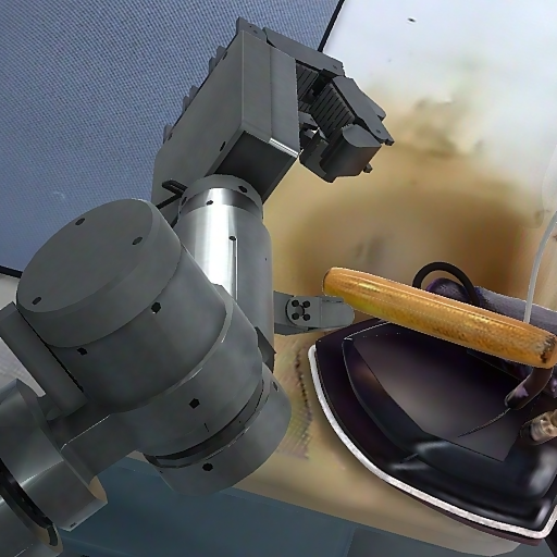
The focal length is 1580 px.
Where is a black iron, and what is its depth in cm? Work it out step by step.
Location: (437, 372)
Edges: (432, 262), (432, 508)
Size in pixels = 508 - 262 = 246 px
Physical size ≈ 16.2 cm
Depth = focal length * physical size / size in pixels = 1580 * 16.2 / 246 = 104.0 cm
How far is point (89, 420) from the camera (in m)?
0.614
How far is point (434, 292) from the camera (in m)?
1.041
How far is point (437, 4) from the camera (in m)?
1.270
